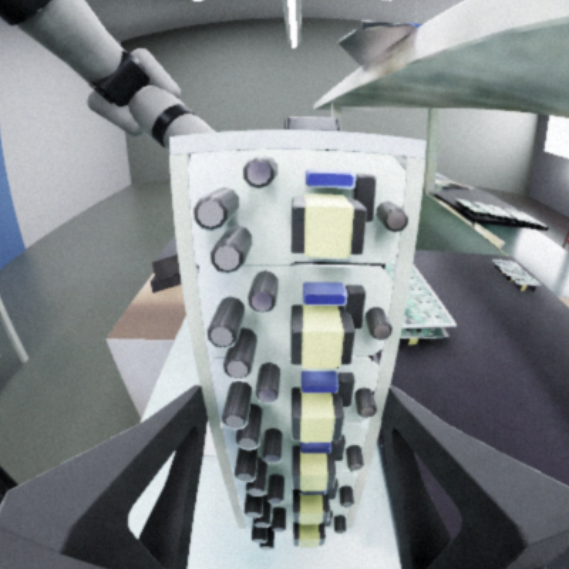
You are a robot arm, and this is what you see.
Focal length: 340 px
Operator: The green circuit board @ <437, 316> or the circuit board panel @ <299, 344>: which one is farther away from the camera?
Robot: the green circuit board
Operator: would the circuit board panel @ <299, 344> be more than 10 centimetres across
Return a boolean.
Robot: false
